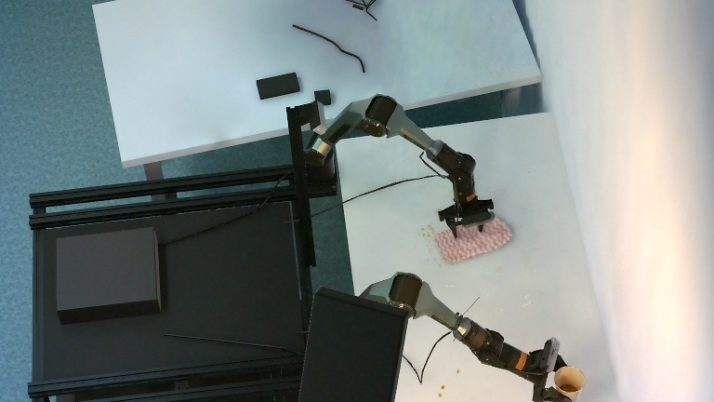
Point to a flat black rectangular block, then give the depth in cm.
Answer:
(265, 88), 479.3 cm

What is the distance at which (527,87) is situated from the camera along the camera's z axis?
515.1cm

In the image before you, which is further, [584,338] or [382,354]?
[584,338]

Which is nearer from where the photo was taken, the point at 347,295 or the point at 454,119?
the point at 347,295

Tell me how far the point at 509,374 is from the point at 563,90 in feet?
2.546

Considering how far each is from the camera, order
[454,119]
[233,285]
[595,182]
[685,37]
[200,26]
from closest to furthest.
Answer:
1. [685,37]
2. [595,182]
3. [233,285]
4. [200,26]
5. [454,119]

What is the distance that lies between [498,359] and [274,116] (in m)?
1.123

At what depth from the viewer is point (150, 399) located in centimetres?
423.5

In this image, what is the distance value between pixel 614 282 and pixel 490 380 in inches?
16.30

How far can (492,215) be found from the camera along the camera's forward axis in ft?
14.275

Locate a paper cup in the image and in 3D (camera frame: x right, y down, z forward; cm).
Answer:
[575, 383], at (52.4, 43.9, 409.6)

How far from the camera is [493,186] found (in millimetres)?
4576

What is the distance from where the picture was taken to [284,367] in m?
4.292

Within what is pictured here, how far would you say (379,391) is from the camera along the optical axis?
313.4 centimetres

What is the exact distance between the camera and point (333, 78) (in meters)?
4.829

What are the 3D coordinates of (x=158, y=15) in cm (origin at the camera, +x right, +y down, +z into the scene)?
(-58.3, -54.5, 500.6)

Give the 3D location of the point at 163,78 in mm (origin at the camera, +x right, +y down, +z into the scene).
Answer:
(-552, -348, 4858)

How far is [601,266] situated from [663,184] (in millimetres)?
857

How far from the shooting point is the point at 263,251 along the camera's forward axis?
4.512 m
